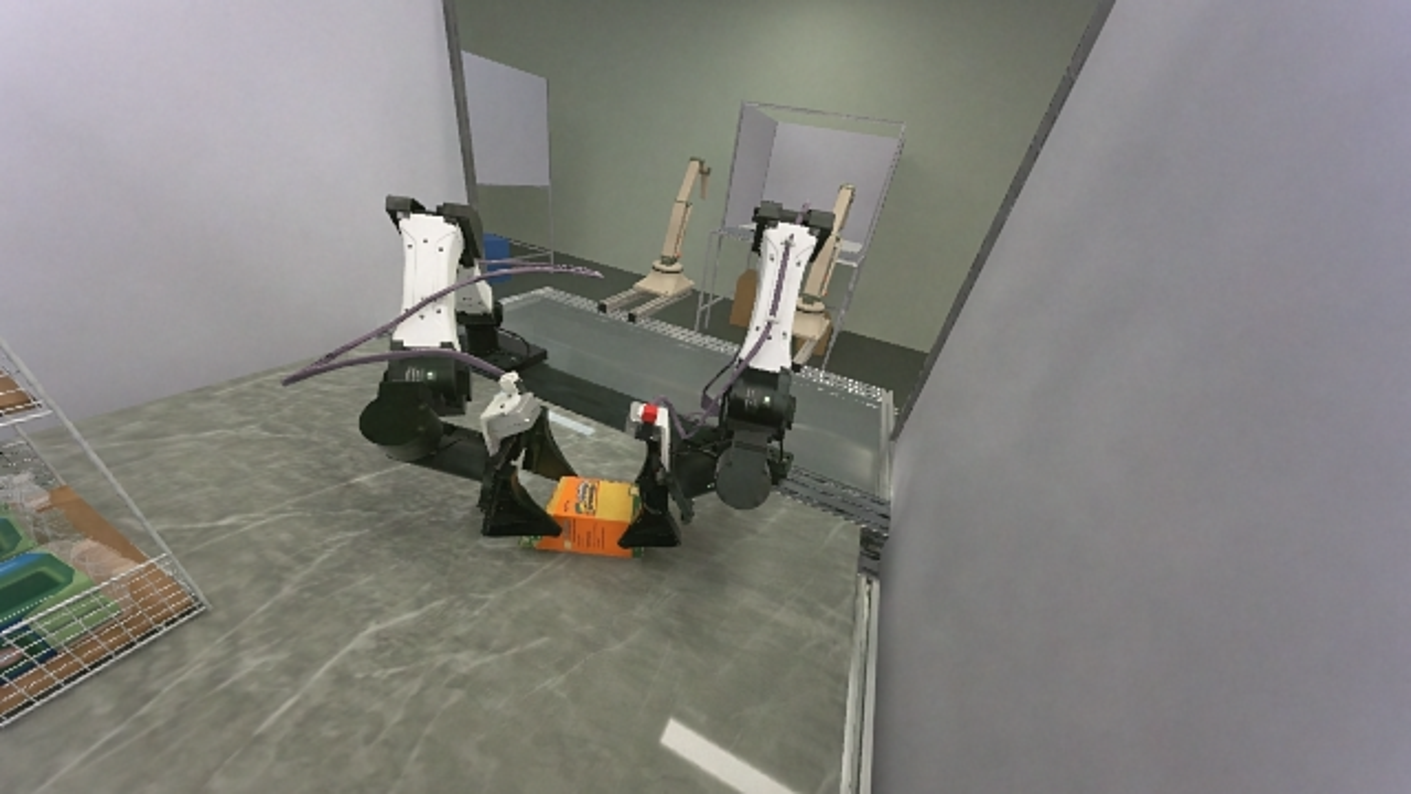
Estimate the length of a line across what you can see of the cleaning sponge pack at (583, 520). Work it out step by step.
Real span ≈ 9.4 cm
Opposite edges: (580, 553), (587, 478)
Span in pixels = sqrt((587 - 580)^2 + (553 - 478)^2) = 75 px
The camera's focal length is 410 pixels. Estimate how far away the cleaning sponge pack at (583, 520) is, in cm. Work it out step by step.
Distance = focal length * real span / span in pixels = 410 * 9.4 / 75 = 51.4 cm
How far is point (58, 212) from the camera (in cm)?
56.0
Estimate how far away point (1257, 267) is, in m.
0.195
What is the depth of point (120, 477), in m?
0.532
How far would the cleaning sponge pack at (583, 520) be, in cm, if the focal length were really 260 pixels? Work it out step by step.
Distance = focal length * real span / span in pixels = 260 * 9.4 / 75 = 32.6 cm
